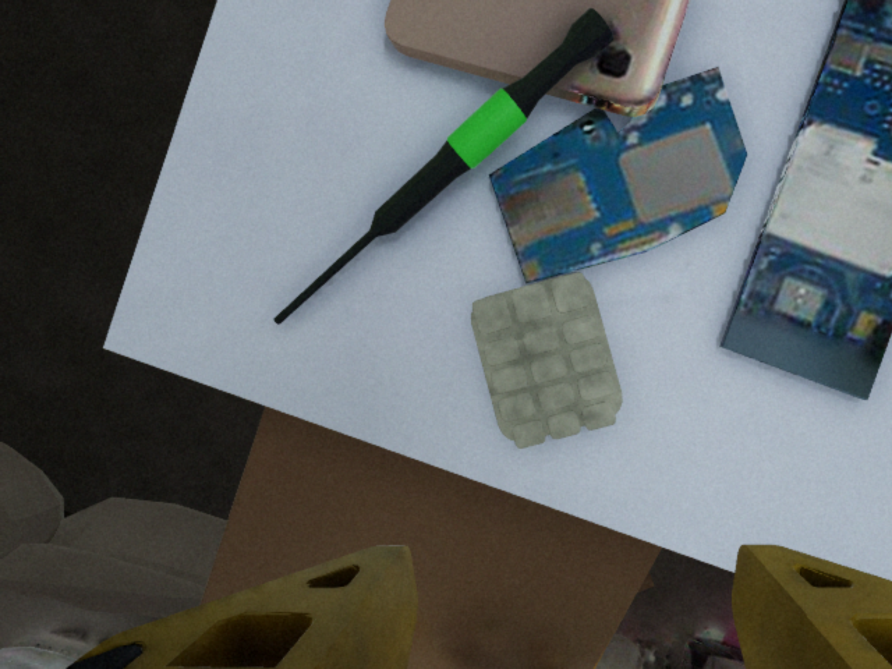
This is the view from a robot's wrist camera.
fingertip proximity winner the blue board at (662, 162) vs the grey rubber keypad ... grey rubber keypad
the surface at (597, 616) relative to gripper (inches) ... right: 0.6, down: 5.2 and forward: 4.0
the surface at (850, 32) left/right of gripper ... right
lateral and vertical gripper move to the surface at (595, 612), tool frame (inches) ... right: 0.6 and down: 5.1
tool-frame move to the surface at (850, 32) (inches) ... right: 3.4, up: 3.1 and forward: 5.4
